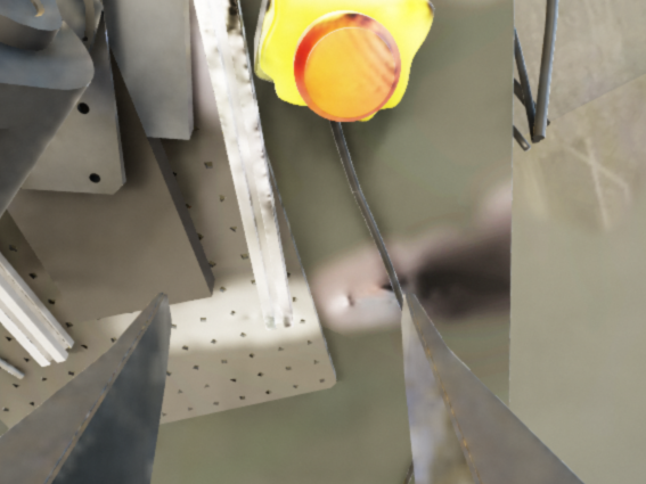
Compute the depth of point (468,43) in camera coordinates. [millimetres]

297 millimetres

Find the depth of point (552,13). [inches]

12.4 inches

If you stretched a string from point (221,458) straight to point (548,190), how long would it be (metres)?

1.360 metres

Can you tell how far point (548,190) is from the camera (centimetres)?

152.5 centimetres

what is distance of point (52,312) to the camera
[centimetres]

37.1 centimetres

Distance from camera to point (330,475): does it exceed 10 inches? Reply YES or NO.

YES

